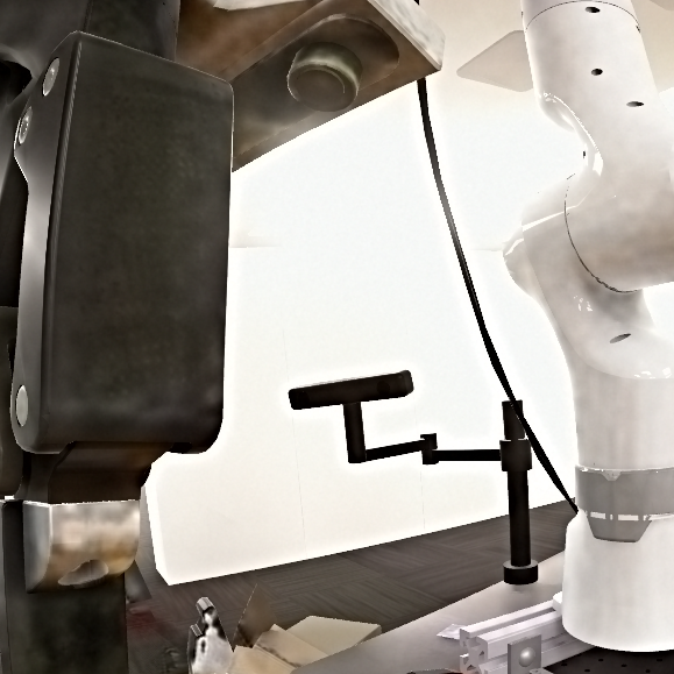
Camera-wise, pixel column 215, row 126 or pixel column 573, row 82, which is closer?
pixel column 215, row 126
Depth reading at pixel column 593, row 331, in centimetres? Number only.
48.0
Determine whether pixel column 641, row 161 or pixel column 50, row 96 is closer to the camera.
pixel column 50, row 96
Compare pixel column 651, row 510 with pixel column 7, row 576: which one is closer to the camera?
pixel column 7, row 576
